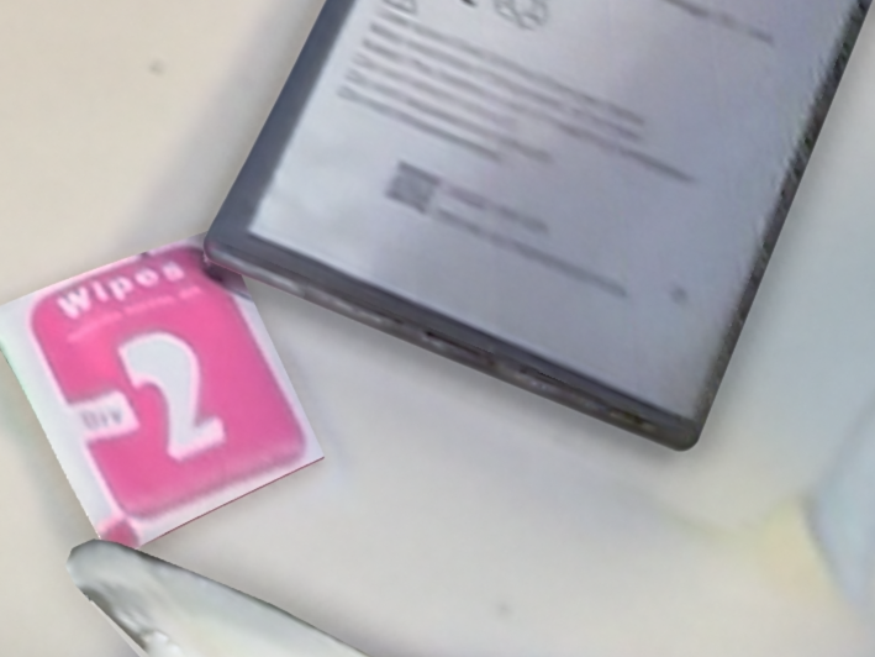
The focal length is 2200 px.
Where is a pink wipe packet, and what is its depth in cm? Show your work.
Position in the image: (101, 358)
Edge pixels: (97, 267), (214, 509)
Size in pixels = √((214 - 97)² + (509 - 267)²) = 269 px
Real size ≈ 3.3 cm
Distance = focal length · real size / size in pixels = 2200 · 3.3 / 269 = 27.0 cm
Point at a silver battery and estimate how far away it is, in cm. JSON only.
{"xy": [564, 177], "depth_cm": 27.1}
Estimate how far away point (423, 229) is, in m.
0.266
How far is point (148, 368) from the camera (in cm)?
26.1
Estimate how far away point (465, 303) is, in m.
0.263
